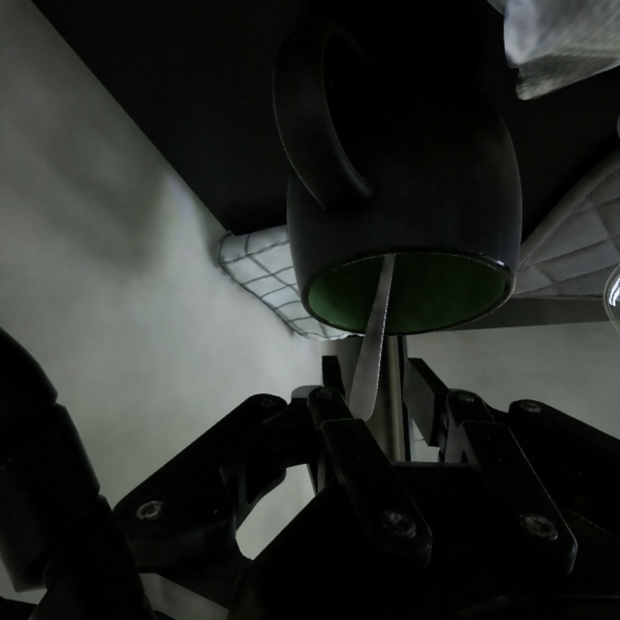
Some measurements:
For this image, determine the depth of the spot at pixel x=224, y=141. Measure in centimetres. I'd estimate 21.6 centimetres.
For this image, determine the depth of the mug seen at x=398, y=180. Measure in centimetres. I'd estimate 12.3 centimetres.
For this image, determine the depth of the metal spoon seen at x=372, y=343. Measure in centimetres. I'd estimate 19.2 centimetres.
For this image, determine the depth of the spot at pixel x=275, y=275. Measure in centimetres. I'd estimate 32.0 centimetres.
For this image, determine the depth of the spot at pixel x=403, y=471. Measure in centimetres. I'd estimate 8.9 centimetres.
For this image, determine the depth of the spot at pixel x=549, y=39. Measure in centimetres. I'd estimate 9.1 centimetres.
